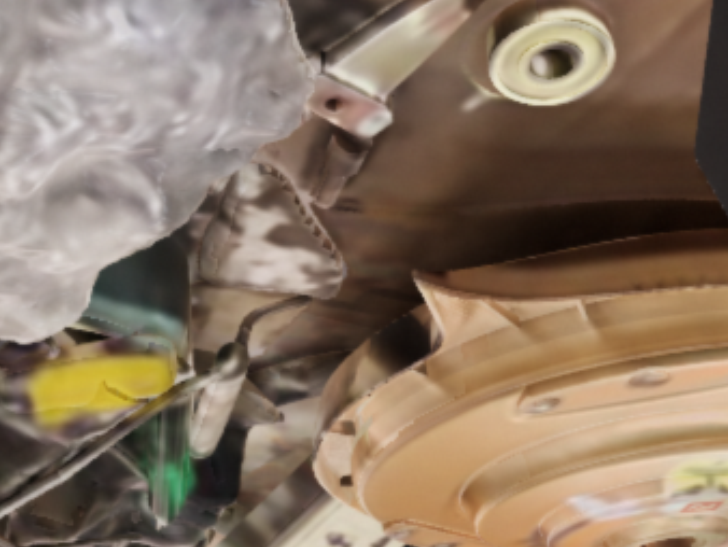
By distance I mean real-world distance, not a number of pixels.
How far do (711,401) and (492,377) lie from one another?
70mm

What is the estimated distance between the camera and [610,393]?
351 mm

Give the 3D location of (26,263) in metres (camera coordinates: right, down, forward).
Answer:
(-0.086, -0.003, 0.306)

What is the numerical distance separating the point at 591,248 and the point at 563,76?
2.08 inches

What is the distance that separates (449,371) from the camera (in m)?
0.367

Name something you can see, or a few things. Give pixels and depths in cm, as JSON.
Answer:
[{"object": "gold stepped round housing", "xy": [597, 446], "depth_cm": 37.3}, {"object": "small cream bearing", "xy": [578, 26], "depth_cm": 29.7}, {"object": "long thin grey rod", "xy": [119, 433], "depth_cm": 35.7}]

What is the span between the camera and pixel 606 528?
1.336 feet

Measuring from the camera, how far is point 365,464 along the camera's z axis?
404 millimetres

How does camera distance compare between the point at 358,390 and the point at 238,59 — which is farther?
the point at 358,390

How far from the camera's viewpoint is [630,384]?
0.347 meters

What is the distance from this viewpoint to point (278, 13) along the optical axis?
0.272 m

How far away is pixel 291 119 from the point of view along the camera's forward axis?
295 mm

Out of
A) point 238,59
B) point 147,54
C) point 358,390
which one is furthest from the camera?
point 358,390

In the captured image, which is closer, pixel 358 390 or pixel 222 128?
pixel 222 128

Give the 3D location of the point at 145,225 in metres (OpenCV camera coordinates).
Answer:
(-0.056, -0.012, 0.304)

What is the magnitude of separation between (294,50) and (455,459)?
0.541 ft

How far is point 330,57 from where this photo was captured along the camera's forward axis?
31.5 centimetres

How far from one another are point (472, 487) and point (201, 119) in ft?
0.607
